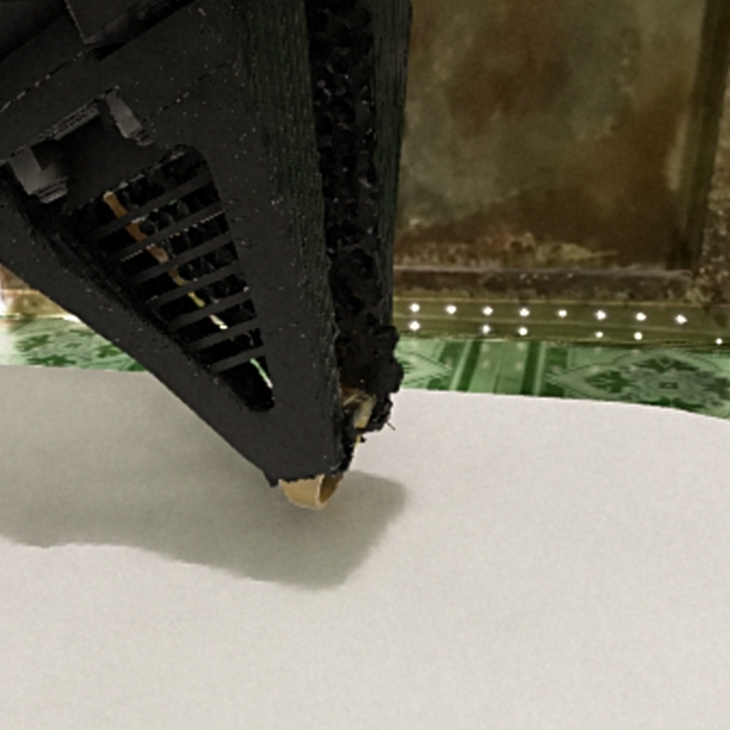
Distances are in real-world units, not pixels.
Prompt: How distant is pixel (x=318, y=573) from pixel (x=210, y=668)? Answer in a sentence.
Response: The distance from pixel (x=210, y=668) to pixel (x=318, y=573) is 3.0 cm.

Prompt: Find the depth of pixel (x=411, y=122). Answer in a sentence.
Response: The camera's distance to pixel (x=411, y=122) comes out to 98.4 cm.

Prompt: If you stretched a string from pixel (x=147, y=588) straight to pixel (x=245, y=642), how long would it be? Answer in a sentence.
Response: Pixel (x=147, y=588) and pixel (x=245, y=642) are 2.3 cm apart.

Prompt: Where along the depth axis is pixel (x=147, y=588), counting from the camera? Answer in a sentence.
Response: Pixel (x=147, y=588) lies at roughly 15.7 cm from the camera.

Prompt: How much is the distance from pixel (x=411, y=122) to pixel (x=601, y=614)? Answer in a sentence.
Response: The 3D distance between pixel (x=411, y=122) and pixel (x=601, y=614) comes to 87.5 cm.

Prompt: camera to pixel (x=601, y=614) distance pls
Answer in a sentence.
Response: Looking through the camera, pixel (x=601, y=614) is about 15.3 cm away.

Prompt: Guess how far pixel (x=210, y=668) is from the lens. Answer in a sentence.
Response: Pixel (x=210, y=668) appears at a camera distance of 13.8 cm.

